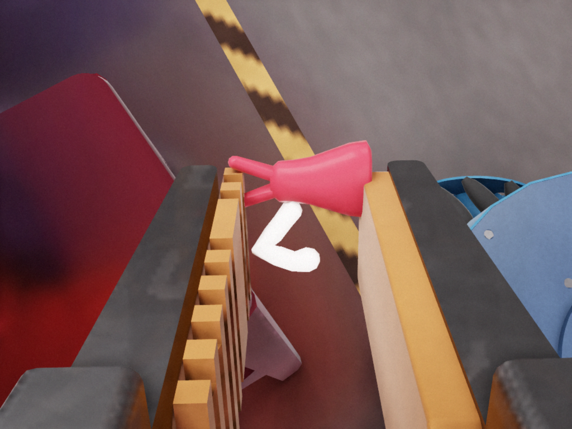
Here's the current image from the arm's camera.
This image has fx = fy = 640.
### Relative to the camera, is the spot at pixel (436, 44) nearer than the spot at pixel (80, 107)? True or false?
False

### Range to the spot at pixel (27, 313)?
52.9 cm

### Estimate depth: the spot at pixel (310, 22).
117.9 cm

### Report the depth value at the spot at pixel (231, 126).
109.9 cm

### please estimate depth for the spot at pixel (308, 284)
103.2 cm

